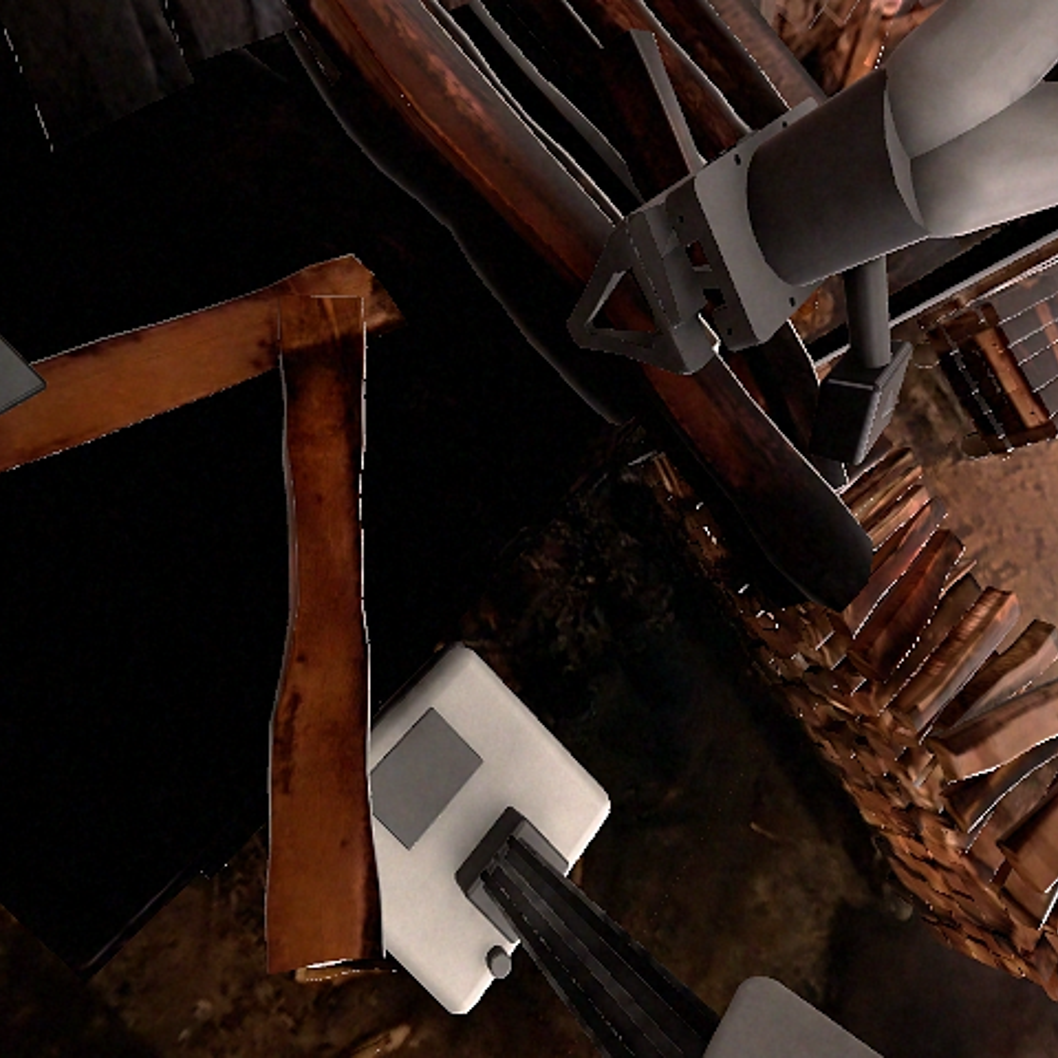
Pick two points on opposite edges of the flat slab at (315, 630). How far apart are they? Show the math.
True span ≈ 44.5 cm
Edge pixels: (304, 295), (326, 965)
Span in pixels = √((326 − 304)² + (965 − 295)²) = 670 px
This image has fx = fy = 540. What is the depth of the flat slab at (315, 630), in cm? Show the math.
Depth = focal length × true span / span in pixels = 540 × 44.5 / 670 = 35.9 cm
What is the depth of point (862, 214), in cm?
17.8
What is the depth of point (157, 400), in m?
0.380
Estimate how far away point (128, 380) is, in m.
0.375
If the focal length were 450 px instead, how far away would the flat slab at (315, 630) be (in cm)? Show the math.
Depth = focal length × true span / span in pixels = 450 × 44.5 / 670 = 29.9 cm
